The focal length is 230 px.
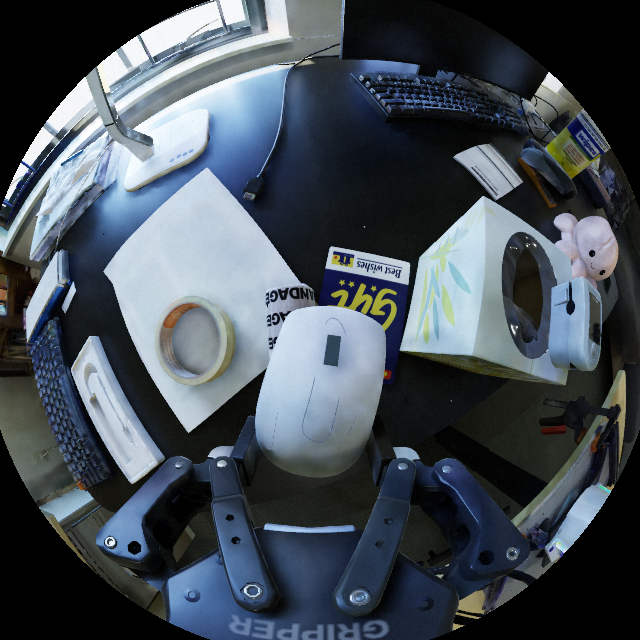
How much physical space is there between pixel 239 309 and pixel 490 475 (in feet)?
2.489

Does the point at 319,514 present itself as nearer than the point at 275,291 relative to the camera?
No

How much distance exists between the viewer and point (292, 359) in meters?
0.107

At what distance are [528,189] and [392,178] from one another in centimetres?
30.7

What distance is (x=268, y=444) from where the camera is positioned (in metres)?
0.101

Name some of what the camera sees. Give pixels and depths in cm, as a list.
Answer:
- blue-grey keyboard (79,419): 20.9 cm
- striped white card (485,164): 26.1 cm
- white desk lamp (165,154): 26.4 cm
- pale tape roll (177,374): 20.7 cm
- white computer mouse (324,382): 10.0 cm
- white flat box (138,458): 20.4 cm

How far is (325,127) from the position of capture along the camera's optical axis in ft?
0.900

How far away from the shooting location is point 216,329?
237 mm

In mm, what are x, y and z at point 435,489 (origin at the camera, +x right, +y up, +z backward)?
(47, -69, -69)

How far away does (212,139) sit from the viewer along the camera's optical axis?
0.905ft

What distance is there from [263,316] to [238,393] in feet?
0.287

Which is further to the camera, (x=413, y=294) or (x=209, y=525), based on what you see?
(x=209, y=525)

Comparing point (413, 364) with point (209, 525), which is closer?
point (413, 364)

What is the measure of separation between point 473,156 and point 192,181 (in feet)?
1.477

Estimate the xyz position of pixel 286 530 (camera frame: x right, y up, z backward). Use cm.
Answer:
(-1.1, -6.7, -5.2)

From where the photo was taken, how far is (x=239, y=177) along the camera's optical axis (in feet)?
0.863

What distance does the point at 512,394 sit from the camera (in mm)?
917

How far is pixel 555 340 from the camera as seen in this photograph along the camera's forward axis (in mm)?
100
